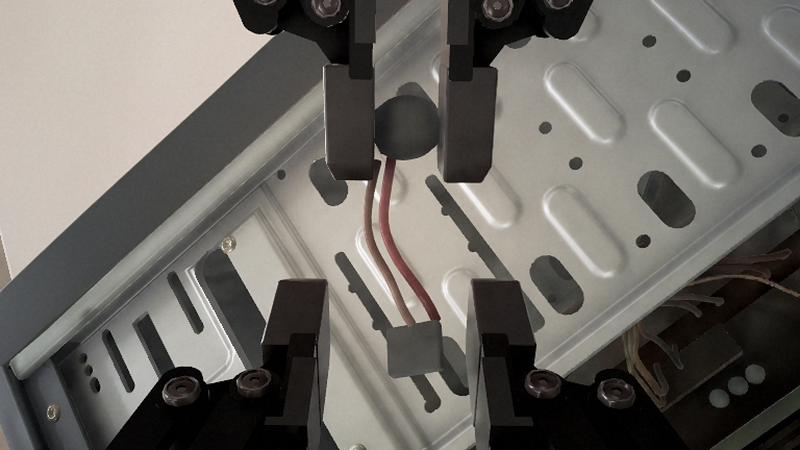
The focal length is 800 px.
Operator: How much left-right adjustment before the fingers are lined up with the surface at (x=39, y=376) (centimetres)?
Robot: 12.2 cm left
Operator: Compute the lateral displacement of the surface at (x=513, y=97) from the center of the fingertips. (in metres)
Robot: 0.034 m right
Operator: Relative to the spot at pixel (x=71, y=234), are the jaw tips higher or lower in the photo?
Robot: lower
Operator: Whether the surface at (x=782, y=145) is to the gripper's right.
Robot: yes
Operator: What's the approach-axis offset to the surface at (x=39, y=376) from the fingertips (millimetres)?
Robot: about 94 mm
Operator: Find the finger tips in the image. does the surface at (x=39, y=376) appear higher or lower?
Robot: lower
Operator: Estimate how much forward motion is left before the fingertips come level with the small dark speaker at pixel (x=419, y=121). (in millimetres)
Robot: about 17 mm
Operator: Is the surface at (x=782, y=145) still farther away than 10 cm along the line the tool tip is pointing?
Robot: no
